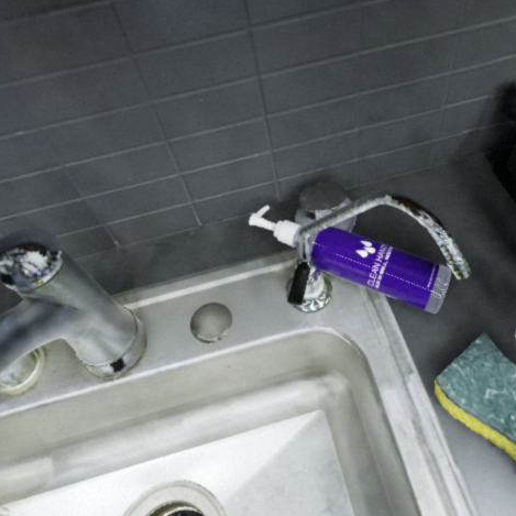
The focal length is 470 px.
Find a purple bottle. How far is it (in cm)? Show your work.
Pixel: (332, 248)
Edges: (368, 288), (385, 244)
Span in the image = √((385 - 368)² + (288 - 244)²) = 47 px
Physical span ≈ 4.7 cm
Depth = focal length × physical span / span in the image = 470 × 4.7 / 47 = 47.0 cm
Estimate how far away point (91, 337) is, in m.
0.408
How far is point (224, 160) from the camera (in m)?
0.492
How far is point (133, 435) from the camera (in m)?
0.530
